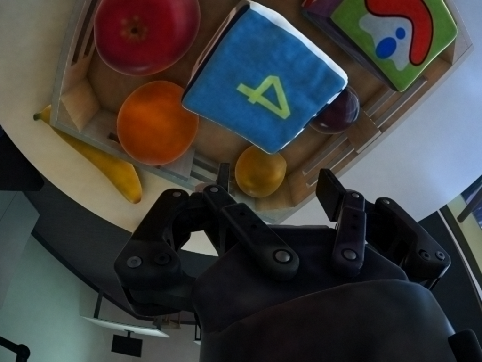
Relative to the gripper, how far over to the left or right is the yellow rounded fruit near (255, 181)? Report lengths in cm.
0.8 cm left.
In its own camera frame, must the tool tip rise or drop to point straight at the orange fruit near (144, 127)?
Up.
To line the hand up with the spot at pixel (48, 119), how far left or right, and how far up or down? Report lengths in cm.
23.3 cm left, 4.7 cm up.
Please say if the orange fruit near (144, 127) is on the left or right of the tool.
Left.
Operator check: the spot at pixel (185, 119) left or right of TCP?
Left.
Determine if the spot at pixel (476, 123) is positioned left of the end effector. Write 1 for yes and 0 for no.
0
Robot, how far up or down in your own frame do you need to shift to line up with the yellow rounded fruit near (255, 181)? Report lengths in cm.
3.6 cm down.
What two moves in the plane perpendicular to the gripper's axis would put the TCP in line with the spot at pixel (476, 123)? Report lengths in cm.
34.1 cm right, 4.9 cm up.
